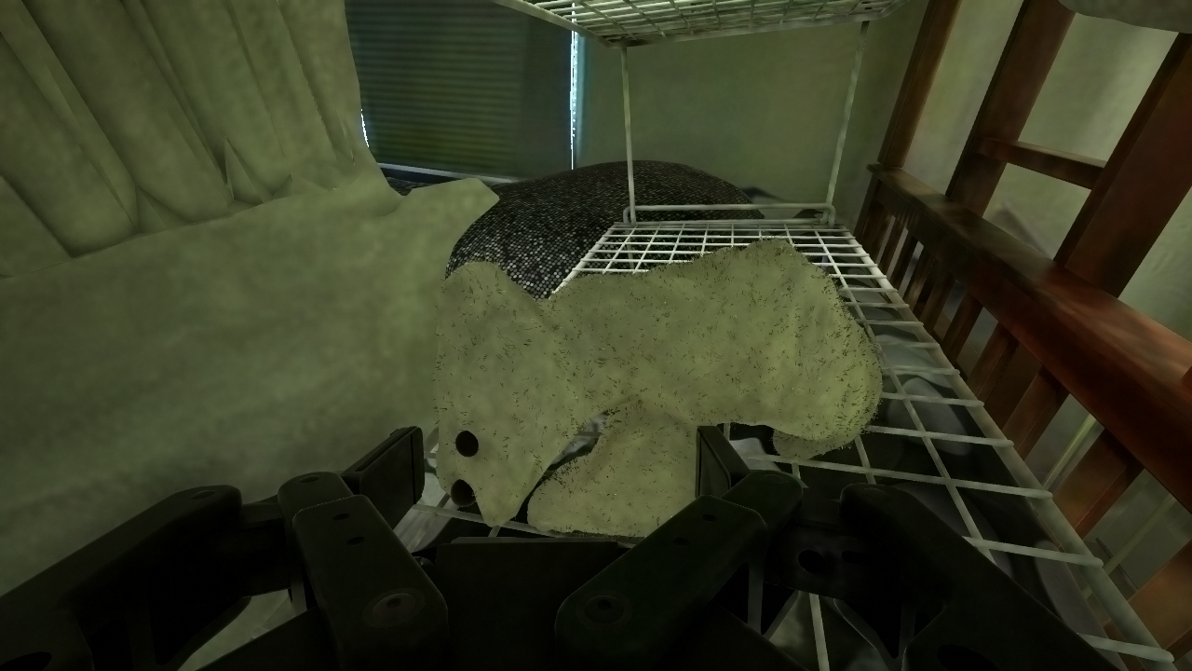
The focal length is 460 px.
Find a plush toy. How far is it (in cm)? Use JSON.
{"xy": [531, 363], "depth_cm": 14.0}
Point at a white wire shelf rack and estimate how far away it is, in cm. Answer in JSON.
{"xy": [1153, 654], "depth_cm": 11.7}
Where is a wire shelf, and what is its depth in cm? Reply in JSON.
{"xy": [585, 30], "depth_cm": 38.5}
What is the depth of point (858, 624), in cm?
8.8
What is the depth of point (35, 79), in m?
0.094
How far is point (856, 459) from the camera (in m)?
0.400
